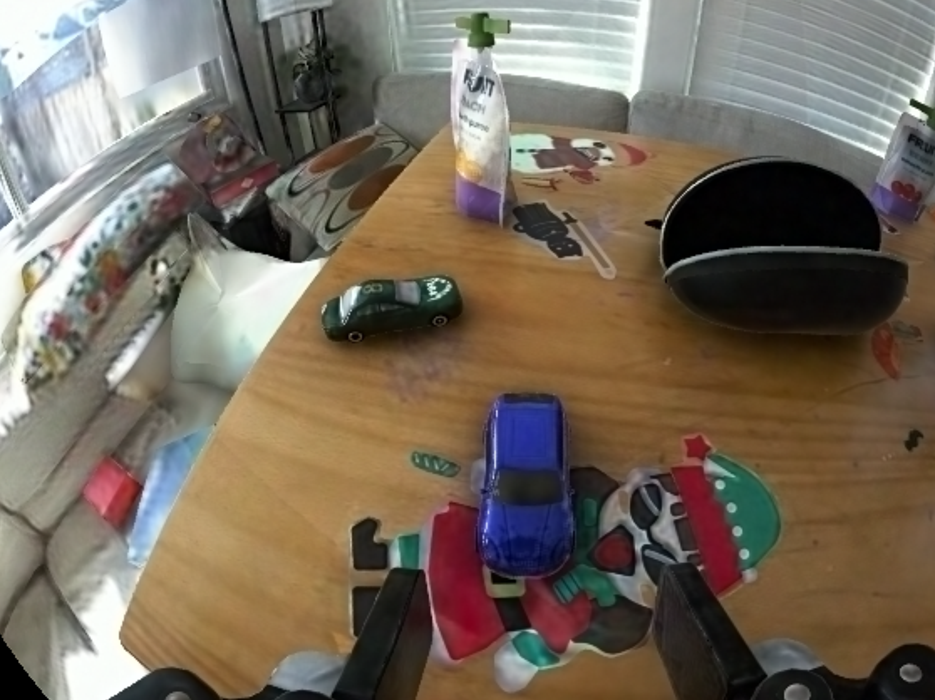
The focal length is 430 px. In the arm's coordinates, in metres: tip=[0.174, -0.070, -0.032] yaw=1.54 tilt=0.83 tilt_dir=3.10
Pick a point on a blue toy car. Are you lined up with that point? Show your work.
Blue toy car: pixel (521, 439)
Where the gripper would land if it went straight down: (532, 615)
Gap right in the picture ≈ -0.004 m
Gap up in the picture ≈ 0.058 m
Picture right, in the arm's axes = (cos(yaw), sin(yaw)) = (cos(1.54), sin(1.54)) = (0.031, 1.000)
Picture up, in the arm's axes = (-sin(yaw), cos(yaw)) = (-1.000, 0.031)
Move = gap right × picture right + gap up × picture up = -0.004 × (0.031, 1.000) + 0.058 × (-1.000, 0.031) = (-0.058, -0.002) m
Target = tip + move = (0.174, -0.070) + (-0.058, -0.002) = (0.116, -0.072) m
Length of the move = √((-0.058)² + (-0.002)²) = 0.058 m
Lined up (within 0.02 m)? 0.058 ≥ 0.02, so no
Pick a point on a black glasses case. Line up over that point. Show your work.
Black glasses case: pixel (791, 218)
Where the gripper would land if it went straight down: (532, 615)
Gap right in the picture ≈ 0.175 m
Gap up in the picture ≈ 0.202 m
Picture right, in the arm's axes = (cos(yaw), sin(yaw)) = (cos(1.54), sin(1.54)) = (0.031, 1.000)
Picture up, in the arm's axes = (-sin(yaw), cos(yaw)) = (-1.000, 0.031)
Move = gap right × picture right + gap up × picture up = 0.175 × (0.031, 1.000) + 0.202 × (-1.000, 0.031) = (-0.197, 0.181) m
Target = tip + move = (0.174, -0.070) + (-0.197, 0.181) = (-0.023, 0.111) m
Length of the move = √((-0.197)² + 0.181²) = 0.268 m
Already lined up (within 0.02 m)? 0.268 ≥ 0.02, so no
